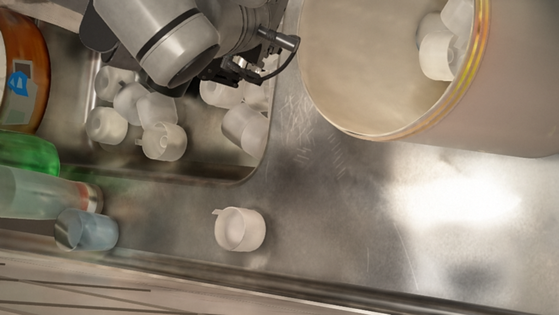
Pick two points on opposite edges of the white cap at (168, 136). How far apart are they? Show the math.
Physical size ≈ 6.2 cm
Edge pixels: (148, 157), (180, 126)
Apparent size = √((180 − 148)² + (157 − 126)²) = 45 px
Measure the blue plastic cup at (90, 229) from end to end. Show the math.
Physical size ≈ 8.6 cm
Edge pixels: (54, 229), (118, 229)
Apparent size = 118 − 54 = 64 px
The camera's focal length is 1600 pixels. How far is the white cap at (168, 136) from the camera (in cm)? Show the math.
Distance from the camera = focal length × physical size ÷ apparent size = 1600 × 6.2 ÷ 45 = 220.4 cm
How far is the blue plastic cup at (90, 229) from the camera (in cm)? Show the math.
Distance from the camera = focal length × physical size ÷ apparent size = 1600 × 8.6 ÷ 64 = 215.0 cm
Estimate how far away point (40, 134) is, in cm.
234.1
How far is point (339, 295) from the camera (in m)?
1.865
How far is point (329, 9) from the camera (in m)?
1.621
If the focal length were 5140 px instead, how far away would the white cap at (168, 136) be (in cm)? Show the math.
Distance from the camera = focal length × physical size ÷ apparent size = 5140 × 6.2 ÷ 45 = 708.2 cm
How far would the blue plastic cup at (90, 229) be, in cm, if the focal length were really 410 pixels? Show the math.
Distance from the camera = focal length × physical size ÷ apparent size = 410 × 8.6 ÷ 64 = 55.1 cm
